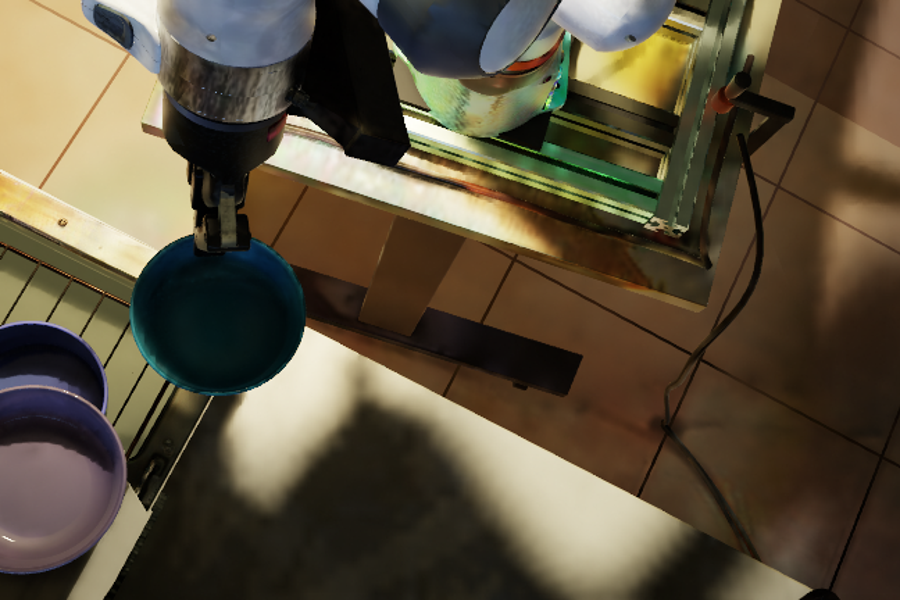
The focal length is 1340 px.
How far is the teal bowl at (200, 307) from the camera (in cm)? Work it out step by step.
Real span ≈ 11.7 cm
Opposite edges: (129, 309), (305, 321)
Span in the image = √((305 - 129)² + (321 - 309)²) = 176 px
Distance = focal length · real span / span in the image = 1340 · 11.7 / 176 = 89.1 cm
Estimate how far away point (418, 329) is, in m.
2.060
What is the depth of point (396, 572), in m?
1.158
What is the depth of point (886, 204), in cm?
241.6
